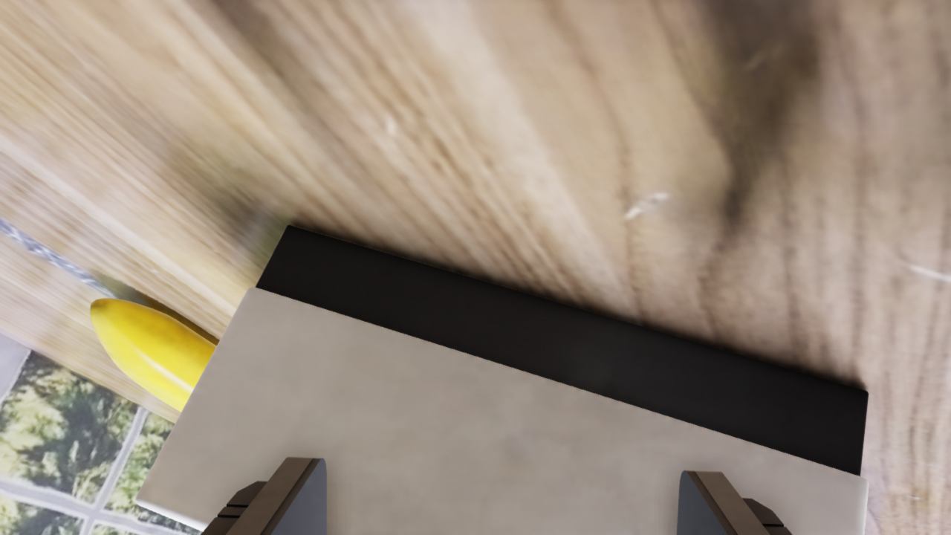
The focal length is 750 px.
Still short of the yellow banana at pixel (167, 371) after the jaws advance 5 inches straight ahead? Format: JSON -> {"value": true}
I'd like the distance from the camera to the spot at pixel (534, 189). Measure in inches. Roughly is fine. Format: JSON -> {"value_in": 6}
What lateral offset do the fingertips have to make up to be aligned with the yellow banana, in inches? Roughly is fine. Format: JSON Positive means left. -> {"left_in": 6}
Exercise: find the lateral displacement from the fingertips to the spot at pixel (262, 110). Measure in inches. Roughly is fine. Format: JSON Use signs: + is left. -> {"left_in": 2}
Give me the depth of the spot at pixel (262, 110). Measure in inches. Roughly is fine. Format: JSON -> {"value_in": 6}
